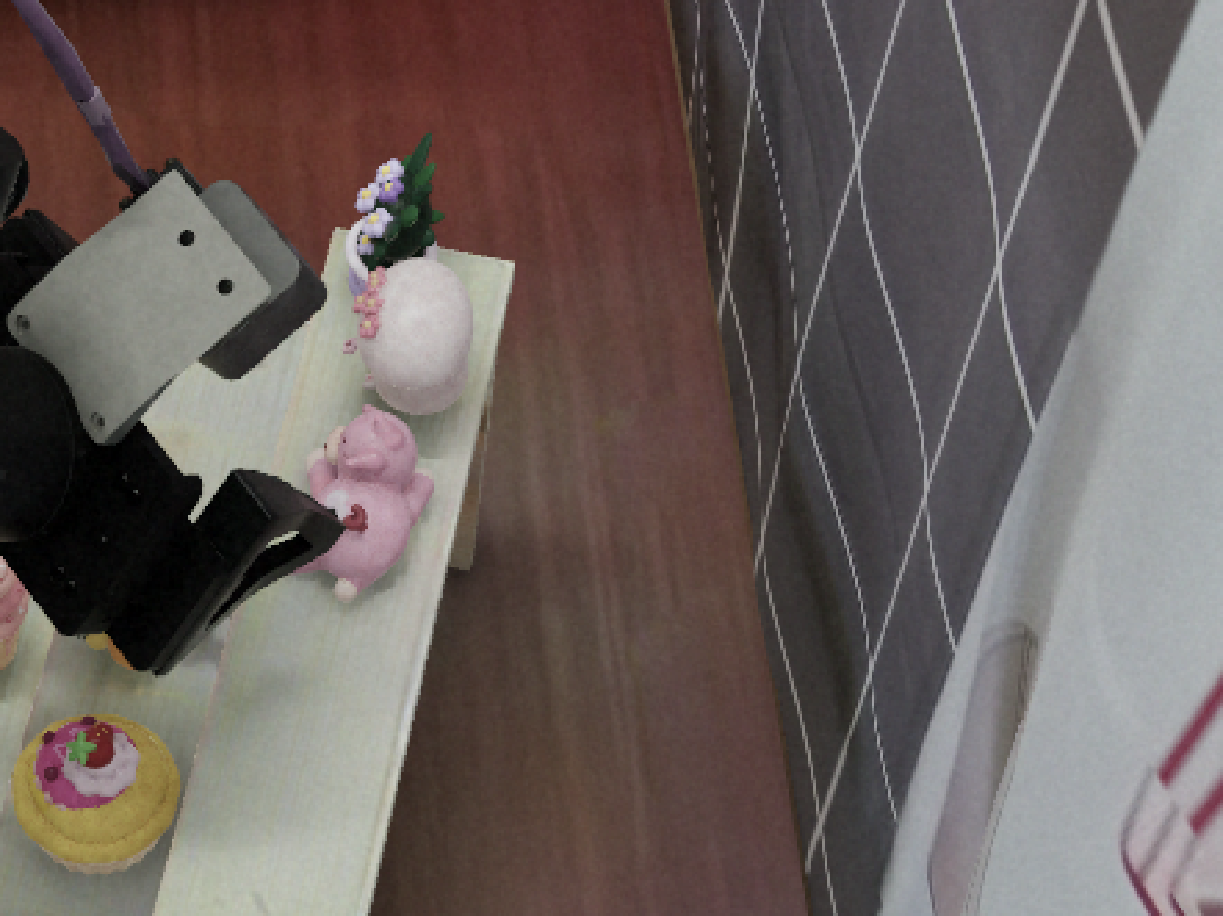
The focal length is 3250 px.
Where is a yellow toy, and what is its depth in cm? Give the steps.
Pixel: (123, 767)
Endpoints: (41, 733), (154, 846)
Size in the image = √((154 - 41)² + (846 - 733)²) = 160 px
Physical size ≈ 5.2 cm
Depth = focal length · physical size / size in the image = 3250 · 5.2 / 160 = 105.6 cm
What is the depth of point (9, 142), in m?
0.87
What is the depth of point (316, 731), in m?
1.06
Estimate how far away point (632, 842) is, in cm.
125.4
